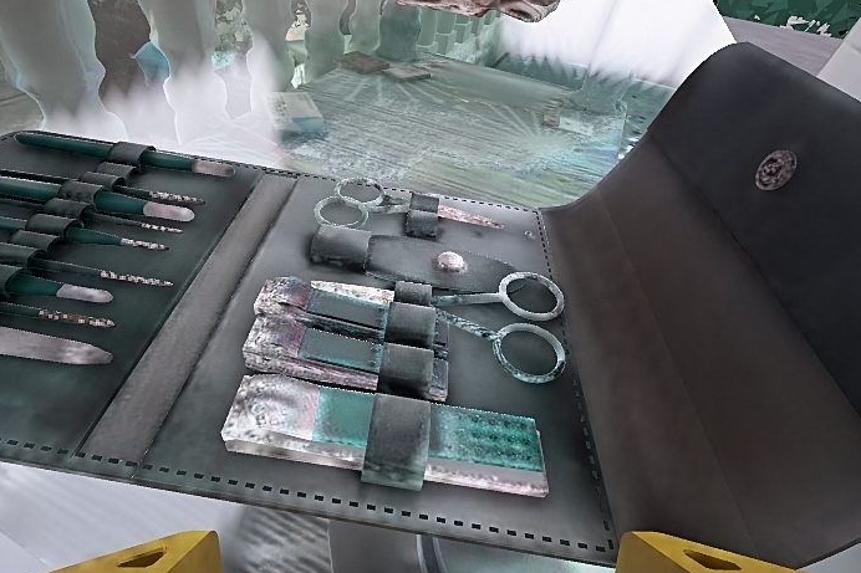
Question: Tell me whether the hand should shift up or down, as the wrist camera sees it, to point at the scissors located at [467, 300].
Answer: up

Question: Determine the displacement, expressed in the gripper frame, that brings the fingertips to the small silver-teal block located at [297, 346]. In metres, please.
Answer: left 0.027 metres, up 0.028 metres, forward 0.035 metres

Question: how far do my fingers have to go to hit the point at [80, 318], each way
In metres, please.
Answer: left 0.086 metres, up 0.032 metres, forward 0.044 metres

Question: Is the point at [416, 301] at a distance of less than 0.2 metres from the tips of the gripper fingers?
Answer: yes

